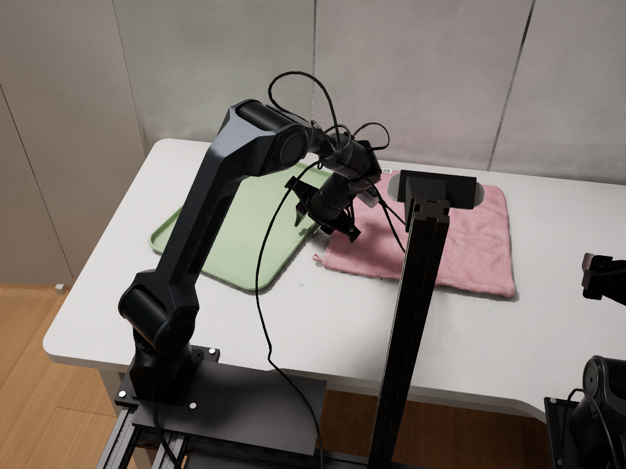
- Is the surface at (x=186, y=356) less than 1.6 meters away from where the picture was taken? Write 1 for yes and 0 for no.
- 1
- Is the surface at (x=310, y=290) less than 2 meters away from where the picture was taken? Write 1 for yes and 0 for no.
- 1
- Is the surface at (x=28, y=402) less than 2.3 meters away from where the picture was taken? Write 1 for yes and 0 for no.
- 1
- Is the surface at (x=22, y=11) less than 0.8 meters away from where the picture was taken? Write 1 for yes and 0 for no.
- 0
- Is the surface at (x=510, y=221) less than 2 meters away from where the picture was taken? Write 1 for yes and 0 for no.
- 1
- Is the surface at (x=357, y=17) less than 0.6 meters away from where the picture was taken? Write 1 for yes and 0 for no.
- 0
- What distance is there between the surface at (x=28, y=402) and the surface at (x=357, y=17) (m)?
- 1.40 meters
